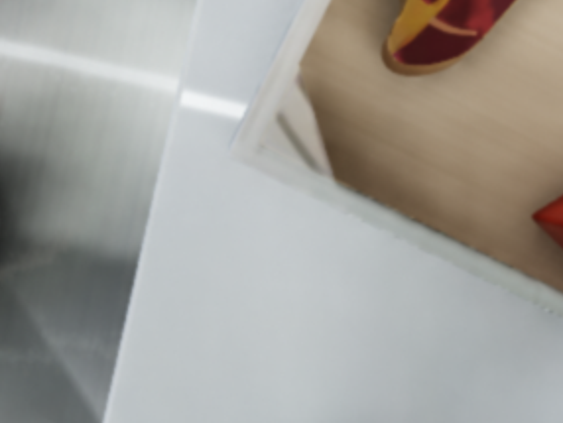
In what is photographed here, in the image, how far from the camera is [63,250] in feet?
1.21

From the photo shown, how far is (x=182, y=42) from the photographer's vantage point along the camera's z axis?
1.181ft

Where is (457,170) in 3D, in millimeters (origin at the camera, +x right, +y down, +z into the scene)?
(44, -10, 200)

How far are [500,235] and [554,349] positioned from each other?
3.5 centimetres

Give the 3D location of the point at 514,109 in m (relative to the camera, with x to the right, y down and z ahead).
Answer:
(0.059, -0.026, 0.199)

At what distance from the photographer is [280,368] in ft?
0.68

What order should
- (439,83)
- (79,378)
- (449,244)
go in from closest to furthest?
(449,244)
(439,83)
(79,378)

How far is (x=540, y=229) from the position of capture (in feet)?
0.66

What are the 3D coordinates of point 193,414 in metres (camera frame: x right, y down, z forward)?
(-0.022, 0.051, 0.208)

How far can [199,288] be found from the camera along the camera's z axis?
205mm

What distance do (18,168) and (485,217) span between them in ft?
0.78

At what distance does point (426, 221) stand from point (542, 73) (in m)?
0.05

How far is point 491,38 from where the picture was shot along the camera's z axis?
19.6 centimetres

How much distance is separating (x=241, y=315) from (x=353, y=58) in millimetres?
71

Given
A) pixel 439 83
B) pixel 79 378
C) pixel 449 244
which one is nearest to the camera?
pixel 449 244

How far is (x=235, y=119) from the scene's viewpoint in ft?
0.66

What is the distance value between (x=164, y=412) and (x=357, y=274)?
0.195ft

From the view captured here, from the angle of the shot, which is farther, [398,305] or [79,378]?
[79,378]

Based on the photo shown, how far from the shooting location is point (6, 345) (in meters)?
0.37

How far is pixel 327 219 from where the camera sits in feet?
0.67

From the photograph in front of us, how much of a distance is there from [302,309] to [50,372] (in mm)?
208

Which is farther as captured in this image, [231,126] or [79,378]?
[79,378]
